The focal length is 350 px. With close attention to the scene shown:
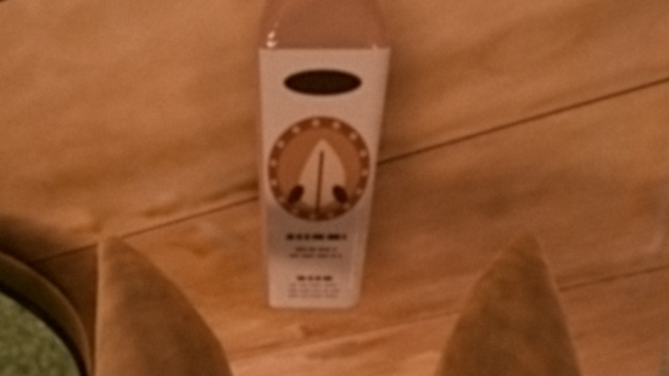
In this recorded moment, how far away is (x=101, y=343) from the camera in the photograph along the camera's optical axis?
7.6 cm

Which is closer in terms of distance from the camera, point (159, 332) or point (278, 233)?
point (159, 332)

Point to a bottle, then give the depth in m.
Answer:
[302,114], 0.146 m

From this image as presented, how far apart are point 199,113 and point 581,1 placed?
21.0 centimetres

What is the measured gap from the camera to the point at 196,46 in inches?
7.03

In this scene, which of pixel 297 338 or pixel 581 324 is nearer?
pixel 297 338

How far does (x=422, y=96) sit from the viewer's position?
20.8cm

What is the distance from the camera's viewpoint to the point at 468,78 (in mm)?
206

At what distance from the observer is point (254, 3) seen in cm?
17.3

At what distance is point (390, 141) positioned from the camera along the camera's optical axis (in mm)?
219

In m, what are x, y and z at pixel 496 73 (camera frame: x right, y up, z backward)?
(0.088, 0.064, -0.206)

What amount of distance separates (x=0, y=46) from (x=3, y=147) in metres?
0.062

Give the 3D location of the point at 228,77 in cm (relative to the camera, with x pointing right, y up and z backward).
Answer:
(-6.0, 6.2, -18.8)

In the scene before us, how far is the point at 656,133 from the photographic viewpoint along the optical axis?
0.777 ft

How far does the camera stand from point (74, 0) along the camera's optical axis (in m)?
0.160

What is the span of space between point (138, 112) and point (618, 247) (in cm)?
34.0

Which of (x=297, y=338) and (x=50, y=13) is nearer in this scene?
(x=50, y=13)

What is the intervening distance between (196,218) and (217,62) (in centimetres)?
10.6
